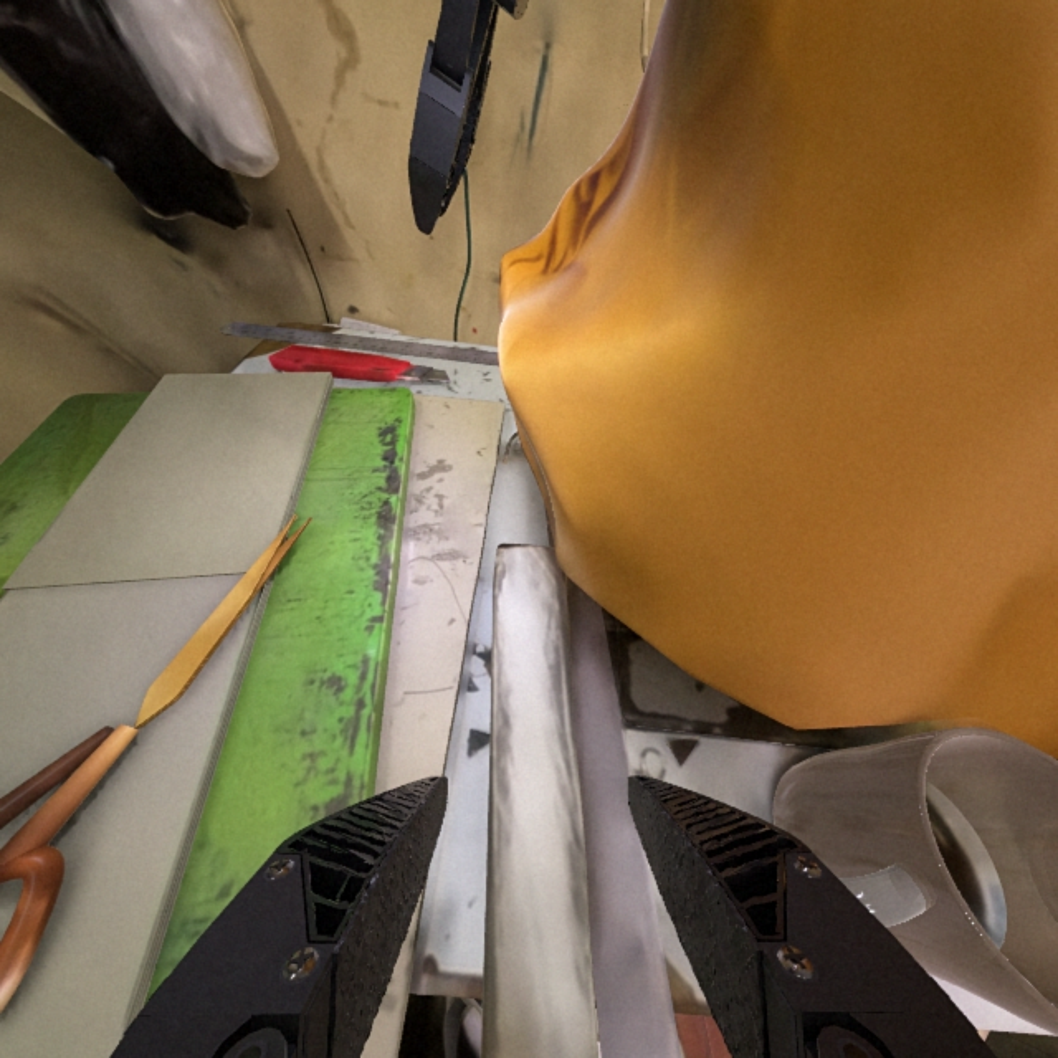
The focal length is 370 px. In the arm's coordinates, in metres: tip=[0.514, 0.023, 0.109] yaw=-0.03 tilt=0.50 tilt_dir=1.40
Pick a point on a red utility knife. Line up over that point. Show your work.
Red utility knife: pixel (367, 372)
Going straight down, the gripper lands at: (533, 780)
Gap right in the picture: about -0.157 m
Gap up in the picture: about 0.324 m
Picture right, in the arm's axes = (cos(yaw), sin(yaw)) = (cos(-0.03), sin(-0.03)) = (1.000, -0.030)
Picture up, in the arm's axes = (-sin(yaw), cos(yaw)) = (0.030, 1.000)
Move = gap right * picture right + gap up * picture up = -0.157 * (1.000, -0.030) + 0.324 * (0.030, 1.000) = (-0.147, 0.329) m
Target = tip + move = (0.514, 0.023) + (-0.147, 0.329) = (0.367, 0.352) m
Length of the move = sqrt((-0.147)^2 + 0.329^2) = 0.360 m
Lined up already (within 0.02 m)? 0.360 >= 0.02, so no
